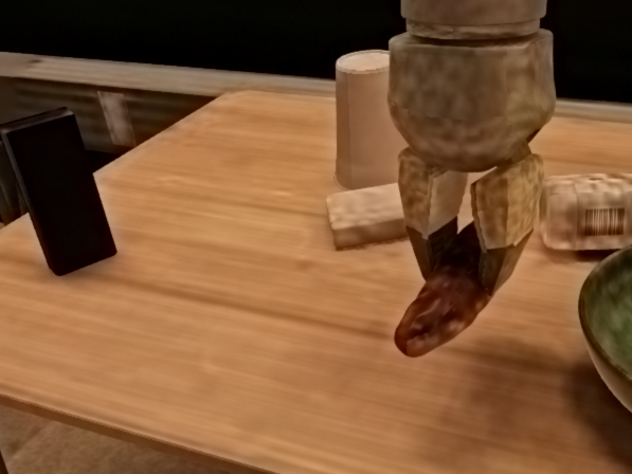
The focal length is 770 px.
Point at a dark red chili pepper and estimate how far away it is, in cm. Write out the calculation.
Pixel: (450, 299)
Edge pixels: (427, 279), (478, 315)
Size in the image = sqrt((478 - 427)^2 + (315 - 279)^2) = 62 px
Real size: about 3.8 cm
Distance from the camera = focal length * real size / size in the image = 770 * 3.8 / 62 = 47.2 cm
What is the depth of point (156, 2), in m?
1.28
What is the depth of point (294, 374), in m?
0.55
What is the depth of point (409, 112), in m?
0.43
